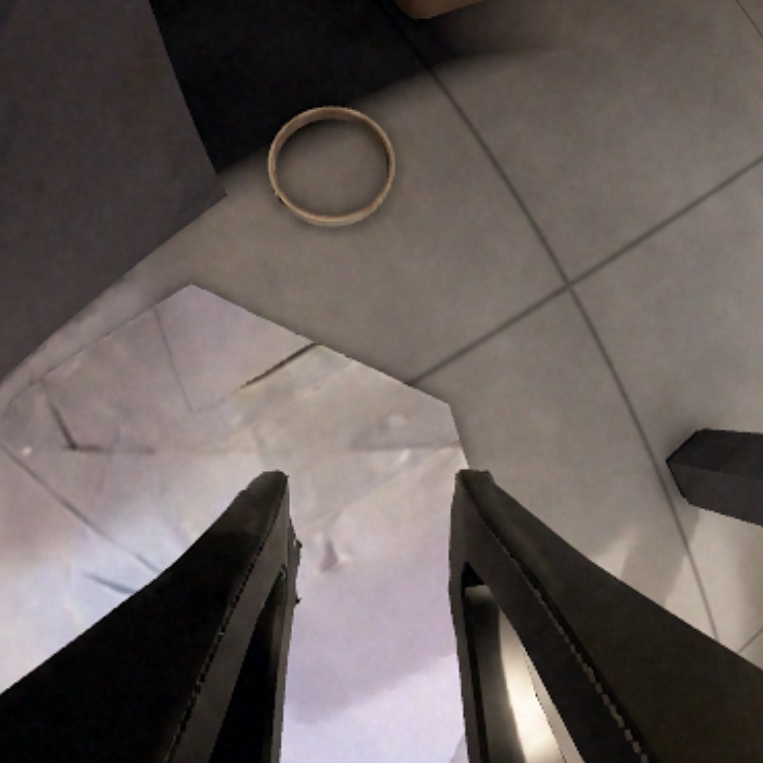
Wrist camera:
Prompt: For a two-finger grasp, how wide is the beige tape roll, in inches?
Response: around 3.4 inches

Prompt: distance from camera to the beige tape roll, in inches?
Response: around 13.5 inches

